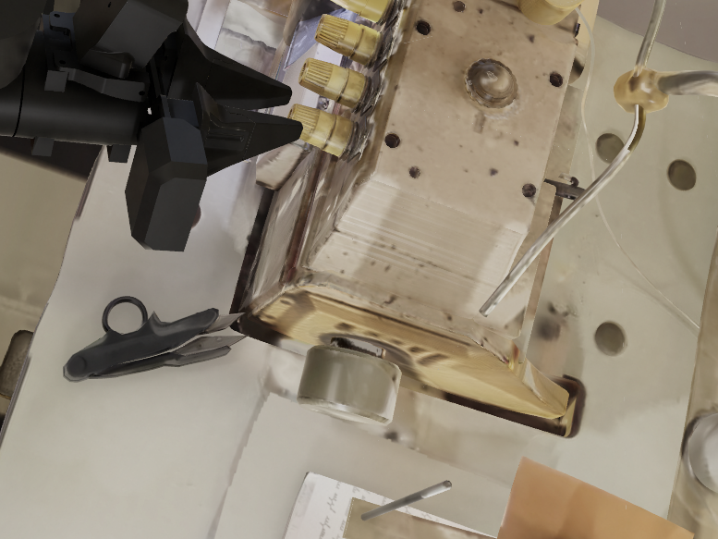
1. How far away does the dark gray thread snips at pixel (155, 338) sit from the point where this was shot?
32.3 inches
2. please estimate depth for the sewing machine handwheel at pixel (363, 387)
30.6 inches
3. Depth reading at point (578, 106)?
33.6 inches
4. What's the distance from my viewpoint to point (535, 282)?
32.1 inches
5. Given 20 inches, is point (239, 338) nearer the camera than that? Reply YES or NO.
NO
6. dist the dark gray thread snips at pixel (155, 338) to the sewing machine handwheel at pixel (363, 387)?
5.9 inches
